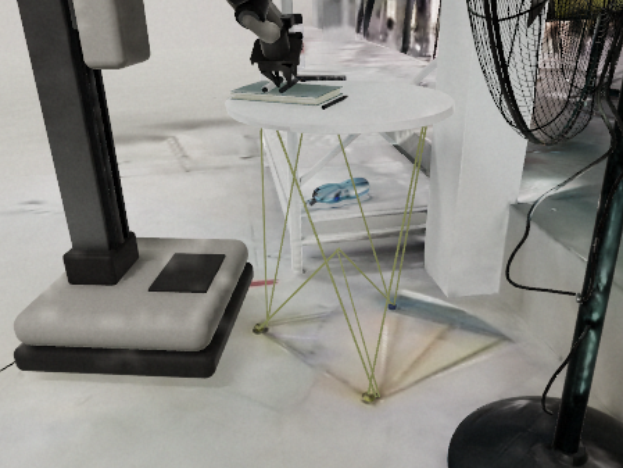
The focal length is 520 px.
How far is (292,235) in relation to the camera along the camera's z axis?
1.733 meters

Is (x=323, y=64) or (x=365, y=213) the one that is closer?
(x=365, y=213)

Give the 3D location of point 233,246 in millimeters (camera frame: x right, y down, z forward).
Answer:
(-228, 36, 1555)

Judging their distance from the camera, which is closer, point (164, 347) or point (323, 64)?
point (164, 347)

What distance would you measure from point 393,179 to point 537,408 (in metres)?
1.128

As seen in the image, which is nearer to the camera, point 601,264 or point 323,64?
point 601,264

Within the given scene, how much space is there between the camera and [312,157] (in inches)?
93.61

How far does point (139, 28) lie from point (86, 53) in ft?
0.452

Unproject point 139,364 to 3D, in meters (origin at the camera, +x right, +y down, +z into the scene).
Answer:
(-0.399, 0.302, 1.248)

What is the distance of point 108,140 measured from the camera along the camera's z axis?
1308 millimetres

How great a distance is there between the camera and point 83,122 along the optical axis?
1214 mm

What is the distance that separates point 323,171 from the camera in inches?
86.42

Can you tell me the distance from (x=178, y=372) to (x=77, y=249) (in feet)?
1.376

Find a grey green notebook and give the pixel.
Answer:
(315,93)

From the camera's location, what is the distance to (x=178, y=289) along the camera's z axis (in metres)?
1.326

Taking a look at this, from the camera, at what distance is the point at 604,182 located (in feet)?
2.574

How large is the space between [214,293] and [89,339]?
0.298m

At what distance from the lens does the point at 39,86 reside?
118.7 centimetres
